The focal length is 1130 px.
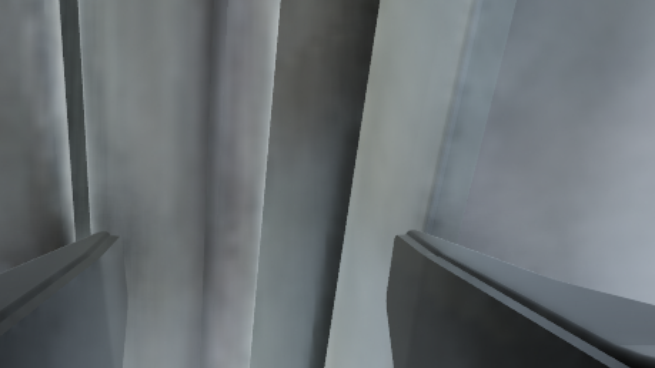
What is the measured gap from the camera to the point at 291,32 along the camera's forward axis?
159 mm

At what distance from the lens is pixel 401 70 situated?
132 mm

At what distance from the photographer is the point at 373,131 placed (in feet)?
0.479

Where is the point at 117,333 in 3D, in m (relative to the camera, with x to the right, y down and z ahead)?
(-0.021, 0.015, 0.115)

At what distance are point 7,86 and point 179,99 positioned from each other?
22 millimetres

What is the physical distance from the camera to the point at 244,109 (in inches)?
4.74

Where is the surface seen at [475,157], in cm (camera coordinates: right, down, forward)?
(1.6, -0.3, 12.2)

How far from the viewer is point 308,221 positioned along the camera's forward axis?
188 millimetres

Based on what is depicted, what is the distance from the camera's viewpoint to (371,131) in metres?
0.147

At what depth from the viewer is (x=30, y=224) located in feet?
0.370

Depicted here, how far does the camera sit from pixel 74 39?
113mm

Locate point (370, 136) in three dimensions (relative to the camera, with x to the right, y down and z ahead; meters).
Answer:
(0.005, -0.006, 0.147)

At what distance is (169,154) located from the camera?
0.404 feet
